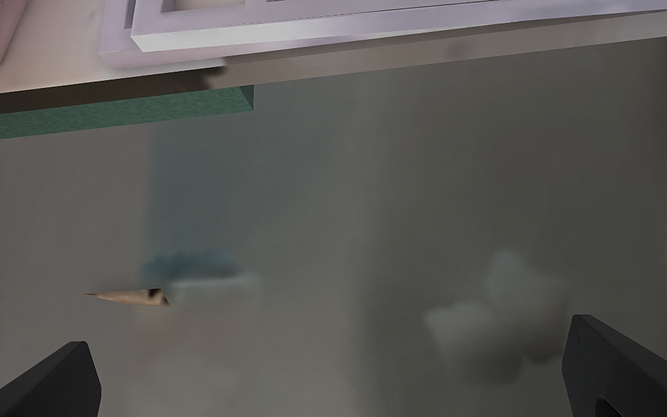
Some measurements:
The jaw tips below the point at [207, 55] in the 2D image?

yep

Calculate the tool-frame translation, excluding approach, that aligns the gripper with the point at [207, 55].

left by 6.0 centimetres / down by 1.2 centimetres

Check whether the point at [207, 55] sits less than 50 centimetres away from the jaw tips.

yep

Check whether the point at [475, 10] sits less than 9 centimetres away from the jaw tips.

nope

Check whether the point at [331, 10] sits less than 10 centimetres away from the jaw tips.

nope

